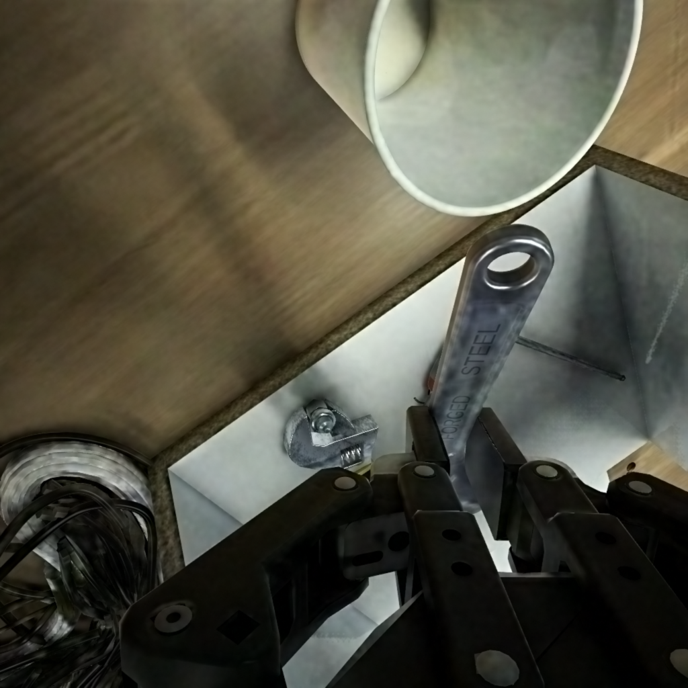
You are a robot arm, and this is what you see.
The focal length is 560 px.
checking depth order, the silver wrench at (476, 365) or the adjustable wrench at (330, 445) nearer the camera?
the silver wrench
checking depth order, the point at (646, 178) or the point at (595, 433) nearer the camera?
the point at (646, 178)
checking depth order, the point at (315, 354) or the point at (313, 514) nearer the camera?
the point at (313, 514)
checking depth order, the point at (398, 234) or the point at (492, 199) nearer the camera?
the point at (492, 199)
How far away does the point at (603, 279) sit from the point where this was shot?
361mm
Estimate the real-world distance between the silver wrench at (476, 365) and the adjustable wrench at (330, 445).
199mm
How far is the point at (603, 279) to the point at (313, 514)?
313mm
